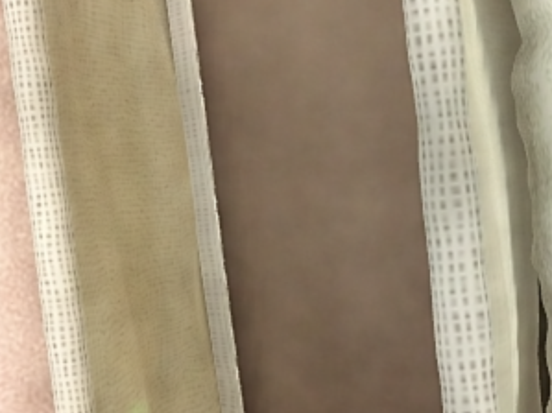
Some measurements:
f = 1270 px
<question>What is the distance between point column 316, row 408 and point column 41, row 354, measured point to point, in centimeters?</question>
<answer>roughly 9.6 centimeters</answer>
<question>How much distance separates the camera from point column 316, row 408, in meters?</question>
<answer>roughly 0.357 meters</answer>
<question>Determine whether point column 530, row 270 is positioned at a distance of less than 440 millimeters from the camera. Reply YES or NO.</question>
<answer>YES</answer>
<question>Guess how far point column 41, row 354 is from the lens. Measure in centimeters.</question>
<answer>roughly 28.9 centimeters</answer>
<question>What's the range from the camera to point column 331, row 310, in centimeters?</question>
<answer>roughly 35.4 centimeters</answer>
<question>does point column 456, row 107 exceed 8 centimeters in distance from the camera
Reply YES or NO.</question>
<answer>YES</answer>
